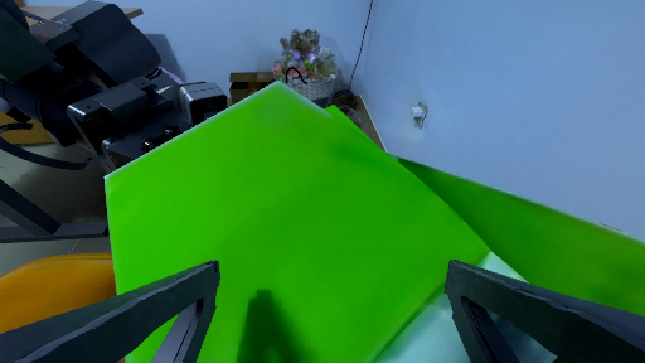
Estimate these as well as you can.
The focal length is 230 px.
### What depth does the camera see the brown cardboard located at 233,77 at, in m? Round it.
About 1.75 meters.

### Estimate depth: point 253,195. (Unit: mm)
Roughly 145 millimeters.

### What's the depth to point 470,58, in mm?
Roughly 715 millimeters from the viewpoint.

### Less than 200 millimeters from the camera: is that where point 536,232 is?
Yes.

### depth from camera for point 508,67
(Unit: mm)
About 588 millimeters from the camera.

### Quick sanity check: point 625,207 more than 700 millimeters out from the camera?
No.

